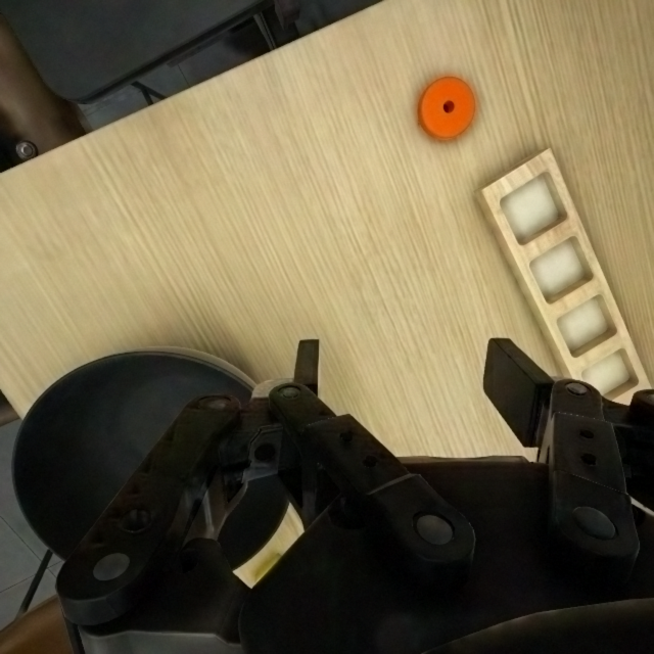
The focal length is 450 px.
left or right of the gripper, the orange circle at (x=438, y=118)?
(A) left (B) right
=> (B) right
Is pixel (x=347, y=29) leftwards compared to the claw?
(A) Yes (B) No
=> (A) Yes
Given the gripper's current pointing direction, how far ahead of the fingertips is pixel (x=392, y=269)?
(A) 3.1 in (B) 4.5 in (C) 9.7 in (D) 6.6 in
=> (D) 6.6 in
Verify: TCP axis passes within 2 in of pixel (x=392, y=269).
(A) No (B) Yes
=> (B) Yes
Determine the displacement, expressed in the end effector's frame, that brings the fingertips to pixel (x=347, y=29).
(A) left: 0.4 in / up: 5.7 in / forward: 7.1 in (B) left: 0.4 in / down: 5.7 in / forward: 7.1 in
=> (A) left: 0.4 in / up: 5.7 in / forward: 7.1 in
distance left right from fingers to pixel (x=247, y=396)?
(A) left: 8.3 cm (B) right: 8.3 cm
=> (A) left: 8.3 cm
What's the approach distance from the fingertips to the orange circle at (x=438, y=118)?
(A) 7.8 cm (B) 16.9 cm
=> (B) 16.9 cm
